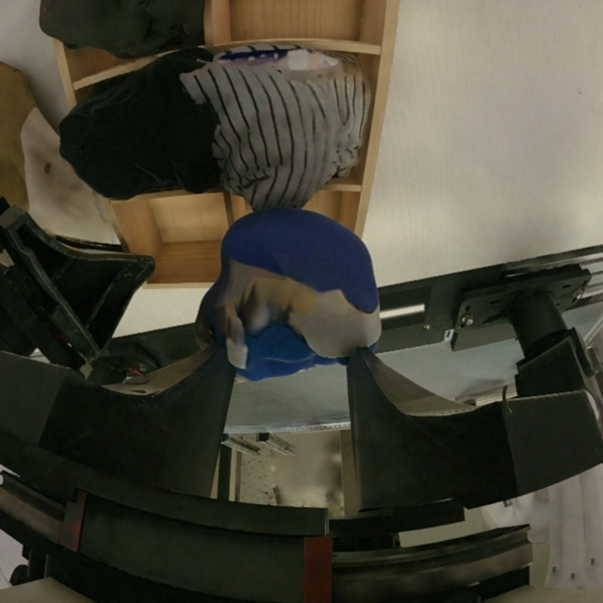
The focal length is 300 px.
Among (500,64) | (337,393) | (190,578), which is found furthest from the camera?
(337,393)

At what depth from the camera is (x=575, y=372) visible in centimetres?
18.5

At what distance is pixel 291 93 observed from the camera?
10.5 centimetres

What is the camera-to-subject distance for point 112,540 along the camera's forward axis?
2.1 centimetres

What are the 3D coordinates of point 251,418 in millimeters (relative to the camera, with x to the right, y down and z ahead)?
(-116, 270, 662)

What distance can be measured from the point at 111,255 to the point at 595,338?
2.677 ft

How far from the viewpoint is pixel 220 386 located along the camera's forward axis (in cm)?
12.0

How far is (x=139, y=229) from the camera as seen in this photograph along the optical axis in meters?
0.20

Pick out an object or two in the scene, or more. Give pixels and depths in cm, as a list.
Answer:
- grey striped rolled underwear (305, 144): 12.0 cm
- black rolled underwear (117, 124): 9.8 cm

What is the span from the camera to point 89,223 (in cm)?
21.0

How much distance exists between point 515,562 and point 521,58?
0.24 meters

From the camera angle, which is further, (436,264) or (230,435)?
(230,435)

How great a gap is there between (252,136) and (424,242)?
0.622 ft

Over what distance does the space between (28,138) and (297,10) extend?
0.635 feet

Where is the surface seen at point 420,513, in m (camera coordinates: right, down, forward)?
(0.031, 0.055, 0.062)

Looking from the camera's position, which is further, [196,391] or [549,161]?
[549,161]

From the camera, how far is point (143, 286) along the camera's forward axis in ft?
0.70

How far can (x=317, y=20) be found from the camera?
0.12 m
